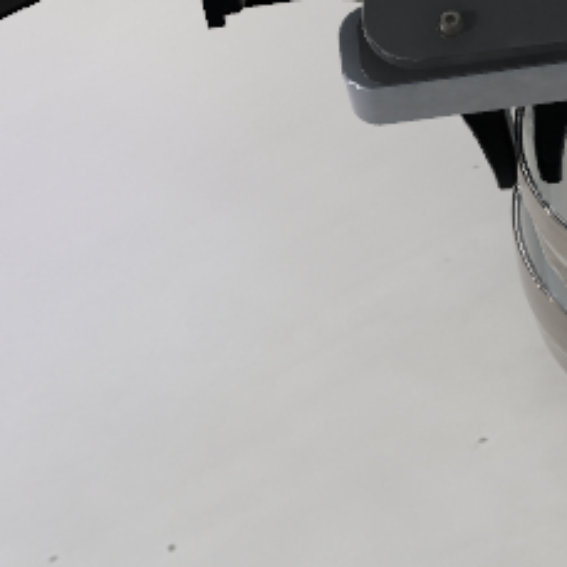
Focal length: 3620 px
How far is pixel [142, 45] from where the picture was taken?

Its depth is about 123.5 centimeters.

How far is pixel [65, 184] from where the picture was taken?

Its depth is about 118.7 centimeters.

How far is pixel [548, 545] from where the picture was taken?

Its depth is about 105.7 centimeters.

How far is pixel [323, 305] from where the picture was taken?

Its depth is about 113.7 centimeters.

How far is pixel [189, 11] from where the picture was taken?

Its depth is about 124.7 centimeters.

How far is pixel [281, 330] from where the picture was taken?

Its depth is about 113.0 centimeters.

depth from camera for pixel [179, 503]

Looks like 108.0 centimeters.

